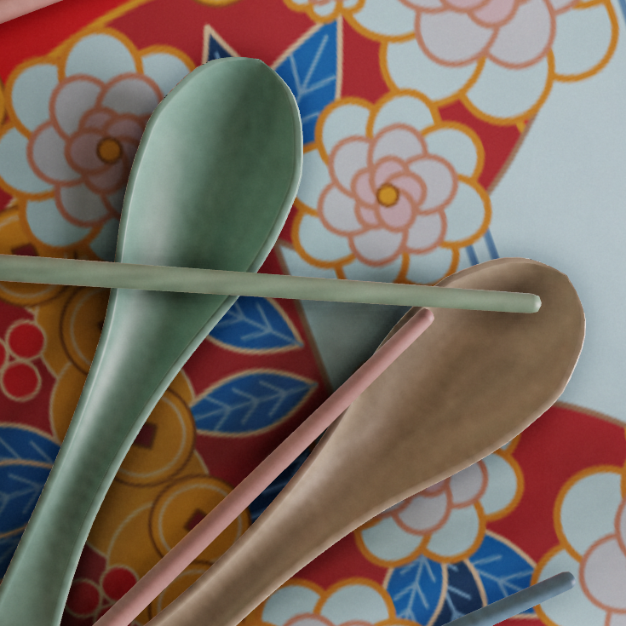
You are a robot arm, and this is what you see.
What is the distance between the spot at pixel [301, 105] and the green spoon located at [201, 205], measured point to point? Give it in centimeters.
About 3.3 cm apart.
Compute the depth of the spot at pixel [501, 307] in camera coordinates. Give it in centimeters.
Roughly 14.7 cm.
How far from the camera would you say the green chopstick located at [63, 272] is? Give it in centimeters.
Maybe 14.7 cm.
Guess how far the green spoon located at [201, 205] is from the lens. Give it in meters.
0.169 m, roughly.
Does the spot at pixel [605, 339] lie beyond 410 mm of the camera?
no
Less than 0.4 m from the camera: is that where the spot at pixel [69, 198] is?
yes
